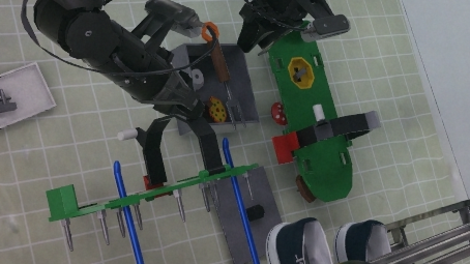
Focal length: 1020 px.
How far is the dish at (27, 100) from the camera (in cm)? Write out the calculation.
Actual span ≈ 6.5 cm
Edge pixels: (10, 71), (28, 118)
Span in pixels = √((28 − 10)² + (118 − 71)²) = 50 px
Depth = focal length × actual span / span in pixels = 1020 × 6.5 / 50 = 132.6 cm
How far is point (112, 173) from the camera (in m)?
1.371
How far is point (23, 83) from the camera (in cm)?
132.2
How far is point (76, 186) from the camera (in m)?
1.328
